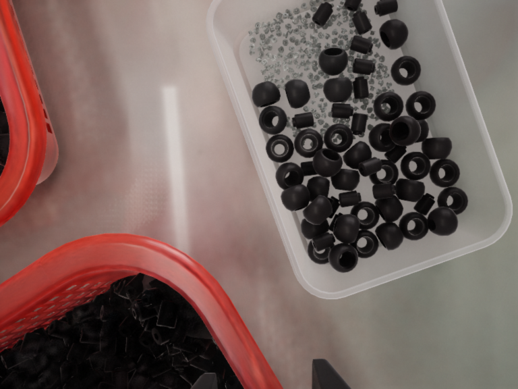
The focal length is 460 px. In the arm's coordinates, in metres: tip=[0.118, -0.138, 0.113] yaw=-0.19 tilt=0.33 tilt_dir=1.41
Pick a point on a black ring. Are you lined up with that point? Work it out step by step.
Black ring: pixel (415, 68)
Spot straight below the gripper: (268, 250)
Offset right in the image ≈ 0.093 m
Offset up in the image ≈ 0.111 m
Image right, in the arm's axes = (cos(yaw), sin(yaw)) = (cos(-0.19), sin(-0.19)) = (0.982, -0.189)
Image up, in the arm's axes = (-sin(yaw), cos(yaw)) = (0.189, 0.982)
Move = offset right * image right + offset up * image up = 0.093 * (0.982, -0.189) + 0.111 * (0.189, 0.982) = (0.112, 0.091) m
Goal = tip + move = (0.118, -0.138) + (0.112, 0.091) = (0.230, -0.047) m
Distance to move = sqrt(0.112^2 + 0.091^2) = 0.144 m
Lined up (within 0.02 m)? 0.144 >= 0.02, so no
